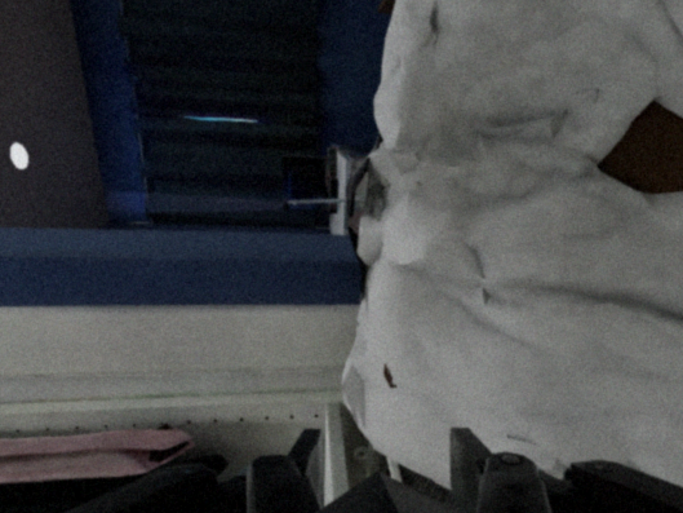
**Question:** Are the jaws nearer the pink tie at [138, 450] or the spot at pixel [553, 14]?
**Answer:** the spot at pixel [553, 14]

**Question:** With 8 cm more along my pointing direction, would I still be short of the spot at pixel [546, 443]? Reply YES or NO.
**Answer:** YES

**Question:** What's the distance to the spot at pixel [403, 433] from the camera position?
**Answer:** 37.5 cm

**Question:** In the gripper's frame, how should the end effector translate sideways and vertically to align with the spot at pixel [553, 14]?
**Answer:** 12.4 cm to the right and 27.0 cm up

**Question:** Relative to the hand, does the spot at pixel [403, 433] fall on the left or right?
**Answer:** right

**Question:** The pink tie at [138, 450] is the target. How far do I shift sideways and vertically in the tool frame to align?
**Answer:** 26.2 cm to the left and 9.0 cm down

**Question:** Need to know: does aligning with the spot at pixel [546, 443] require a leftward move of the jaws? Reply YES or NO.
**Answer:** NO

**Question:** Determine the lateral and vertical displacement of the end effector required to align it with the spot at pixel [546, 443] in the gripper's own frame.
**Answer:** 12.8 cm to the right and 4.4 cm down

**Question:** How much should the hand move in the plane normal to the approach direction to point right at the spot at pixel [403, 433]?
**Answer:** 2.2 cm to the right and 5.0 cm down

